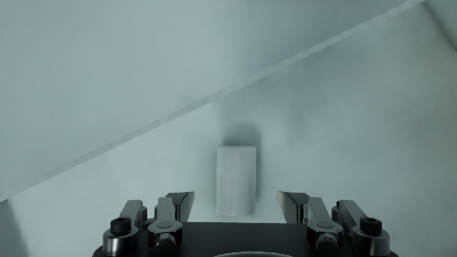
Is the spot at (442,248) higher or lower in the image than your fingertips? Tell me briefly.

The spot at (442,248) is lower in the image.

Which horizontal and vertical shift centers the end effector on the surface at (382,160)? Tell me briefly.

6.1 inches to the right and 0.7 inches up.

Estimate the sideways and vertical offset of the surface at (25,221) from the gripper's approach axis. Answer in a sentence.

The sideways and vertical offset from the gripper's axis to the surface at (25,221) is 8.3 inches to the left and 1.7 inches down.

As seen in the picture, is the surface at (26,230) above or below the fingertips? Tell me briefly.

In the picture, the surface at (26,230) is below the fingertips.

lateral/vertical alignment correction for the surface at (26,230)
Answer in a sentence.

Go 8.2 inches to the left and 2.0 inches down.

